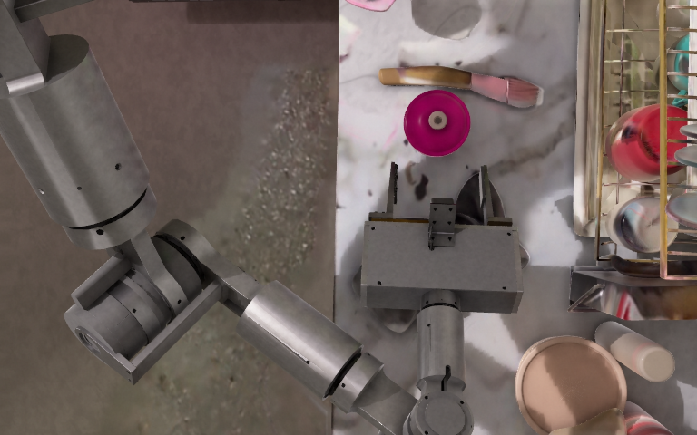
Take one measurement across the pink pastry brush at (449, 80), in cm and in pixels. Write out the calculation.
Physical span ~ 20.6 cm
Opposite edges: (380, 69), (537, 96)
Apparent span = sqrt((537 - 380)**2 + (96 - 69)**2) = 159 px
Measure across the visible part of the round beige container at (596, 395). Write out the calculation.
Physical span ~ 12.9 cm
Opposite edges: (515, 385), (625, 385)
Apparent span = 625 - 515 = 110 px
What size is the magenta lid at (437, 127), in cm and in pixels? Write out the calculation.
Physical span ~ 7.8 cm
Opposite edges: (437, 89), (437, 156)
Apparent span = 156 - 89 = 67 px
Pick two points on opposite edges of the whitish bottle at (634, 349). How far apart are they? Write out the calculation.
Physical span ~ 3.9 cm
Opposite edges: (625, 366), (643, 336)
Apparent span = sqrt((643 - 625)**2 + (366 - 336)**2) = 35 px
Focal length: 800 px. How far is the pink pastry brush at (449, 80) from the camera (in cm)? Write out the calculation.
Distance = focal length * physical span / apparent span = 800 * 20.6 / 159 = 103.6 cm
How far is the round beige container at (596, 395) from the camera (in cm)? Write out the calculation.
Distance = focal length * physical span / apparent span = 800 * 12.9 / 110 = 93.8 cm
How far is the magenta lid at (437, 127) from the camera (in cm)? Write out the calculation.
Distance = focal length * physical span / apparent span = 800 * 7.8 / 67 = 93.1 cm
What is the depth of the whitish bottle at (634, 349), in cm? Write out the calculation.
Distance = focal length * physical span / apparent span = 800 * 3.9 / 35 = 89.1 cm
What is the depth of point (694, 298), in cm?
81.8
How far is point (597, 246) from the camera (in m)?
0.955
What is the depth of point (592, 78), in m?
1.024
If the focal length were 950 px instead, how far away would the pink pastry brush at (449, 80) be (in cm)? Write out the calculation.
Distance = focal length * physical span / apparent span = 950 * 20.6 / 159 = 123.1 cm
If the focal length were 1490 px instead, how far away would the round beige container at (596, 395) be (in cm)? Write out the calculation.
Distance = focal length * physical span / apparent span = 1490 * 12.9 / 110 = 174.7 cm
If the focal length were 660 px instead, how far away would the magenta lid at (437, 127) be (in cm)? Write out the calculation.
Distance = focal length * physical span / apparent span = 660 * 7.8 / 67 = 76.8 cm
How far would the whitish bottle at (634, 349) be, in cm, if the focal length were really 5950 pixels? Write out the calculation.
Distance = focal length * physical span / apparent span = 5950 * 3.9 / 35 = 663.0 cm
